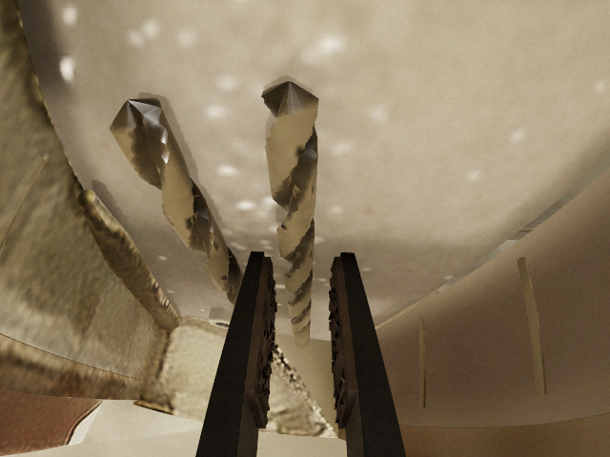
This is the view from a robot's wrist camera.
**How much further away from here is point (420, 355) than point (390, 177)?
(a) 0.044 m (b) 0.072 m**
(a) 0.044 m

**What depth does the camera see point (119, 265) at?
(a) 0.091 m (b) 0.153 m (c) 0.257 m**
(a) 0.091 m

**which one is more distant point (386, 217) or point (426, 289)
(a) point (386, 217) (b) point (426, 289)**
(b) point (426, 289)

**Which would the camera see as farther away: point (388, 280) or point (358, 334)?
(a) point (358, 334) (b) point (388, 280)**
(b) point (388, 280)

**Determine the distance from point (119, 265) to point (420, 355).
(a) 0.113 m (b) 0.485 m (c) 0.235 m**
(a) 0.113 m

